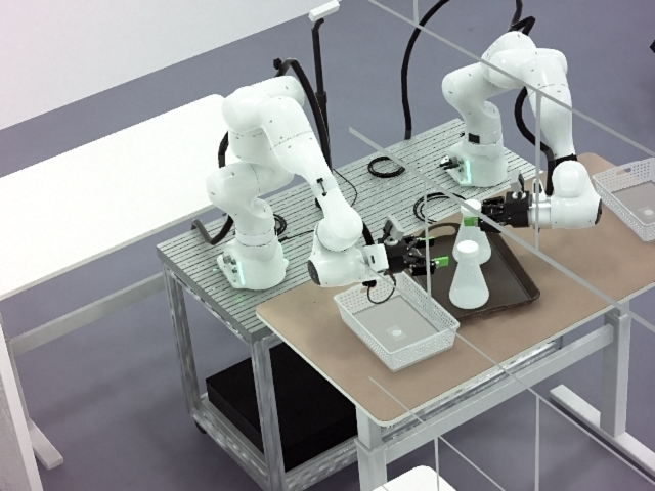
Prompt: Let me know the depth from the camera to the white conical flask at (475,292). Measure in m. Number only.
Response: 3.90

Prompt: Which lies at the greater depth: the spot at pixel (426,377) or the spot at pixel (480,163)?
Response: spot at pixel (480,163)

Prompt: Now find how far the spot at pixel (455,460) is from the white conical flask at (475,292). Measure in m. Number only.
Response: 0.99

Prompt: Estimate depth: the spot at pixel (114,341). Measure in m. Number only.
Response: 5.35

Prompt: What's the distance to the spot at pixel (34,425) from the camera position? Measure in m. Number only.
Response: 4.96

